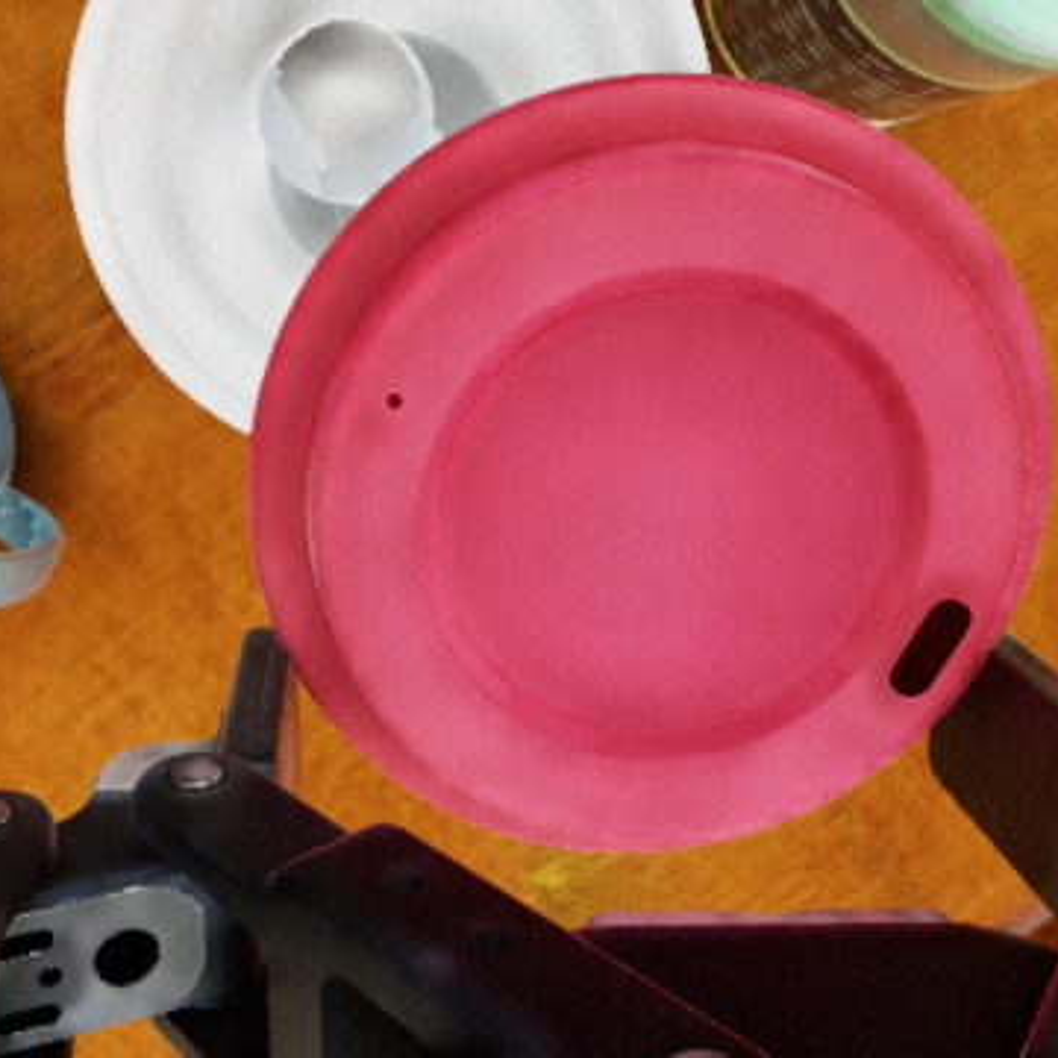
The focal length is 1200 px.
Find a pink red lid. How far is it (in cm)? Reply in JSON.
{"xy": [671, 456], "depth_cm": 13.5}
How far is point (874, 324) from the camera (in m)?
0.12
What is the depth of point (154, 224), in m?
0.19
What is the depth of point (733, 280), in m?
0.12
